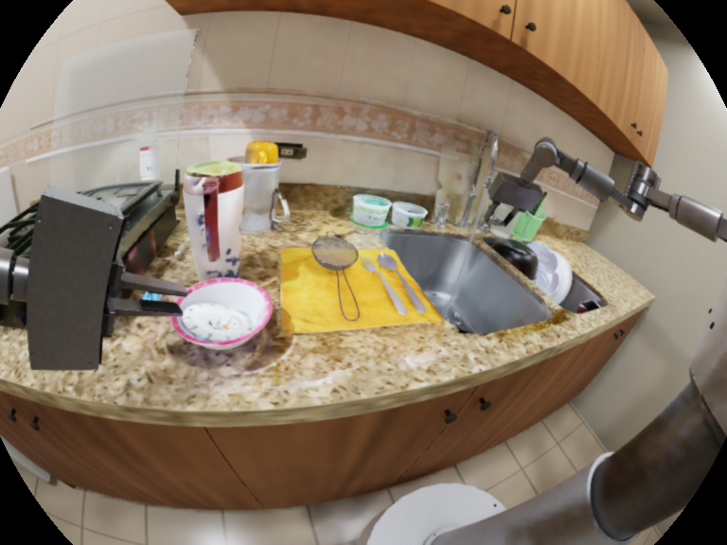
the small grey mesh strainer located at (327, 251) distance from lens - 56.8 cm
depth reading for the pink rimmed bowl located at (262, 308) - 36.3 cm
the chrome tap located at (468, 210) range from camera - 89.6 cm
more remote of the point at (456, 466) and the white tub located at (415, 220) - The point at (456, 466)
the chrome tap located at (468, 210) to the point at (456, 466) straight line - 109.5 cm
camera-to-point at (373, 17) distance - 50.1 cm
